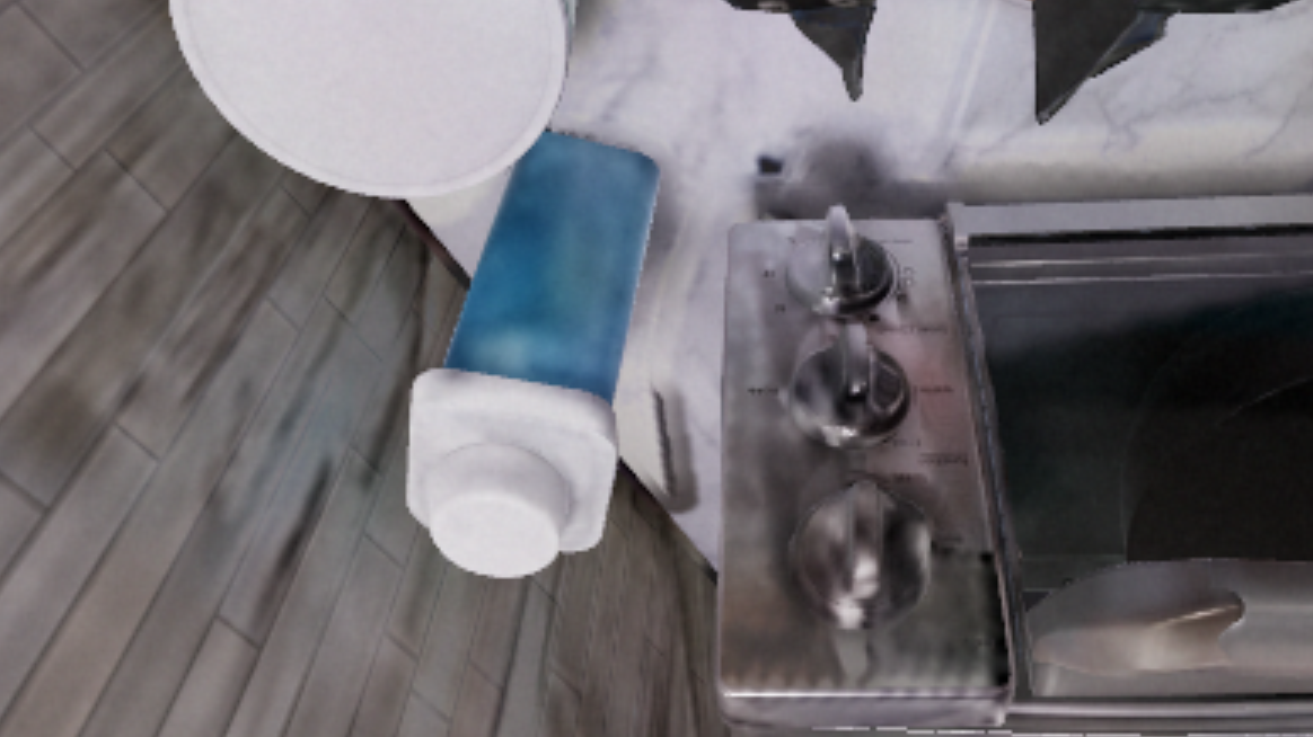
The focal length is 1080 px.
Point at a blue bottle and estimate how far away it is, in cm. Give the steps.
Pixel: (509, 373)
Opposite edges: (457, 326), (625, 351)
Span in the image = sqrt((625 - 457)^2 + (351 - 326)^2) = 170 px
Real span: about 5.2 cm
Distance from the camera = focal length * real span / span in the image = 1080 * 5.2 / 170 = 33.0 cm
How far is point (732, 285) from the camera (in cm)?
37.3
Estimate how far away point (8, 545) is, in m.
0.254
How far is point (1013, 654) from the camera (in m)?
0.284
